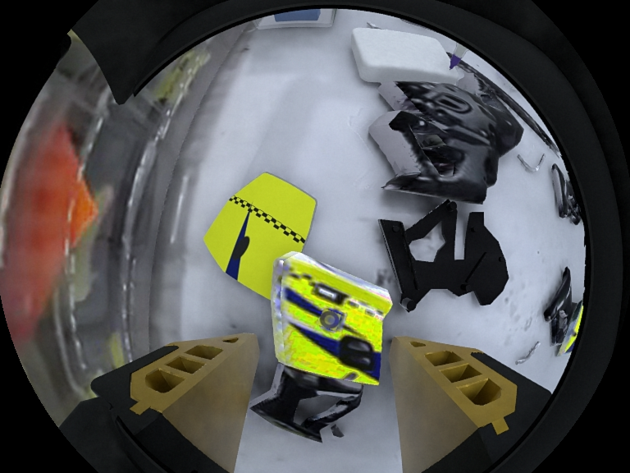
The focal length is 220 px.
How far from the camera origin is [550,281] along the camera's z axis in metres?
0.086

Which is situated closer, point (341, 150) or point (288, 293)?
point (288, 293)

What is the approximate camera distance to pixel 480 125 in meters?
0.078

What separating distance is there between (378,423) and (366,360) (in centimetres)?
5.1

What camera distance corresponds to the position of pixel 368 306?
8.1 centimetres

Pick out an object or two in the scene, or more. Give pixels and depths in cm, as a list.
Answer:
- yellow decal panel (321, 356): 7.7 cm

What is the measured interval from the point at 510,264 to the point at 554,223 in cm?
6.6

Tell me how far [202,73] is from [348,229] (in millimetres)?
138

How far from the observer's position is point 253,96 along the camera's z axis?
0.113 metres

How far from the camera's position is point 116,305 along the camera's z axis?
74 mm

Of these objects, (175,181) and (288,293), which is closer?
(288,293)

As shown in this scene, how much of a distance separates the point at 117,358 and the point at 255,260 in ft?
0.315

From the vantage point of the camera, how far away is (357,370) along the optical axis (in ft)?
0.256

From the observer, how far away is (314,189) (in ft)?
0.336

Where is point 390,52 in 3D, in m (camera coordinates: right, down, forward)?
(0.046, -0.110, 0.094)

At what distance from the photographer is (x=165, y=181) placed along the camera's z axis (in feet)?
0.341

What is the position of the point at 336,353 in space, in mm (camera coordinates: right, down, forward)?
(8, 45, 77)
